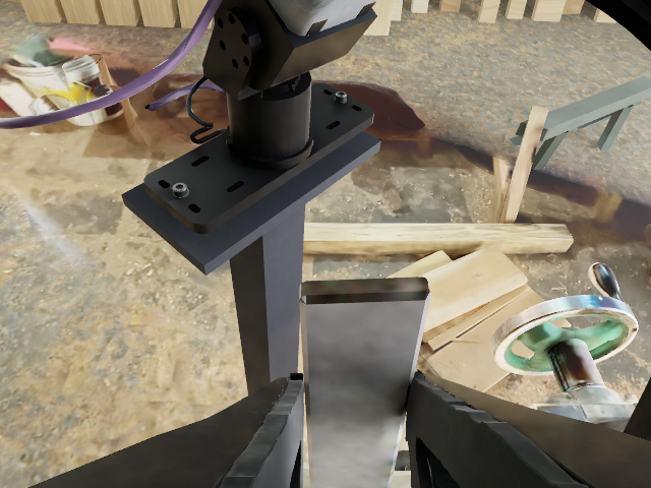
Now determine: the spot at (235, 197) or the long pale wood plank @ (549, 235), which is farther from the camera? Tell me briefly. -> The long pale wood plank @ (549, 235) is farther.
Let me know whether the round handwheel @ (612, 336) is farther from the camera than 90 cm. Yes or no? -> No
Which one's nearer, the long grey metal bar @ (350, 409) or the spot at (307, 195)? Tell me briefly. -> Pretty sure it's the long grey metal bar @ (350, 409).
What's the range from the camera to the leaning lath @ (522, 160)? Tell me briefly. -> 157.0 cm.
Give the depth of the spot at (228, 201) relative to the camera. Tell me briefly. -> The spot at (228, 201) sits about 33.9 cm away.
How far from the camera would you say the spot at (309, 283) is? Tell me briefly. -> Maybe 7.6 cm.
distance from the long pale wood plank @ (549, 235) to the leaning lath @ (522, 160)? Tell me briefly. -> Looks like 26.9 cm.
